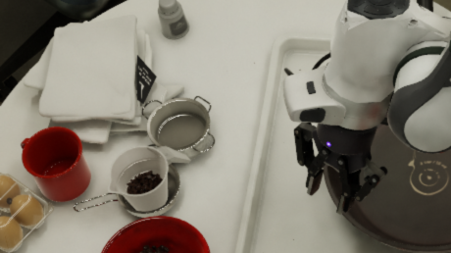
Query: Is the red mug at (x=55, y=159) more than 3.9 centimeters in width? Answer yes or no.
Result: Yes.
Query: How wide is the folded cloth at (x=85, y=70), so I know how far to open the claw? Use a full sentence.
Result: The width of the folded cloth at (x=85, y=70) is 14 centimeters.
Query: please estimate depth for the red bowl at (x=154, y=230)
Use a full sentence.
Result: The range from the camera to the red bowl at (x=154, y=230) is 198 centimeters.
